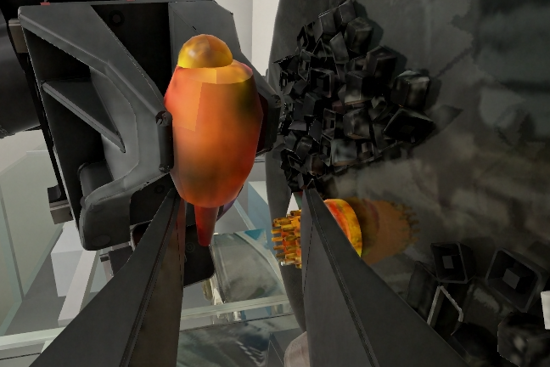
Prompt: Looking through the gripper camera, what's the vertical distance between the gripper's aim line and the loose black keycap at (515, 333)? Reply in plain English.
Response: According to the wrist camera, the loose black keycap at (515, 333) sits relative to the claw's center line at 0.053 m down.

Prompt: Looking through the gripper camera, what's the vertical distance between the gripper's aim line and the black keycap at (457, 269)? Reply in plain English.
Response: According to the wrist camera, the black keycap at (457, 269) sits relative to the claw's center line at 0.057 m down.

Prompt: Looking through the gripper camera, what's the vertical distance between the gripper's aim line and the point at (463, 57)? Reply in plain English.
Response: According to the wrist camera, the point at (463, 57) sits relative to the claw's center line at 0.029 m up.

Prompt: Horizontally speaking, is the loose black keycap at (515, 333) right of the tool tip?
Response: yes

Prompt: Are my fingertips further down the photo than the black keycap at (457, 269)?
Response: No.

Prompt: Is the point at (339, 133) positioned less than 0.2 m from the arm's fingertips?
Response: yes

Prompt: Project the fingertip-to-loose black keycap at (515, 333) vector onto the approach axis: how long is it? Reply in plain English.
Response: In the gripper's forward direction, the gap from the tips to the loose black keycap at (515, 333) measures 0.006 m.

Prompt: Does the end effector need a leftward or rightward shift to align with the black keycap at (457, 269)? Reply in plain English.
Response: Relative to the gripper, the black keycap at (457, 269) is on the right.

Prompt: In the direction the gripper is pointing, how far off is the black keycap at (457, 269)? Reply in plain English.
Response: In the gripper's forward direction, the gap from the tips to the black keycap at (457, 269) measures 0.042 m.

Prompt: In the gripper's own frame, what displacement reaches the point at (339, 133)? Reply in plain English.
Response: The hand-frame displacement from the fingertips to the point at (339, 133) is 0.067 m right, 0.033 m down and 0.144 m forward.

